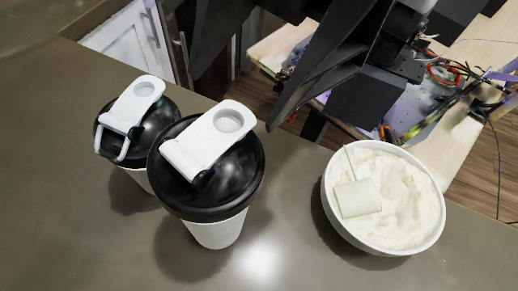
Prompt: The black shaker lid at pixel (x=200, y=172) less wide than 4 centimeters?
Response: no

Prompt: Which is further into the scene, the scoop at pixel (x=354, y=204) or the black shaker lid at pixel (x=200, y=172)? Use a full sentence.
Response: Out of the scoop at pixel (x=354, y=204) and the black shaker lid at pixel (x=200, y=172), the one further from the camera is the scoop.

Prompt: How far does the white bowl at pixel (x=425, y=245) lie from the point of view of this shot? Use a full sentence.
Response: The distance from the camera to the white bowl at pixel (x=425, y=245) is 32.8 centimeters.

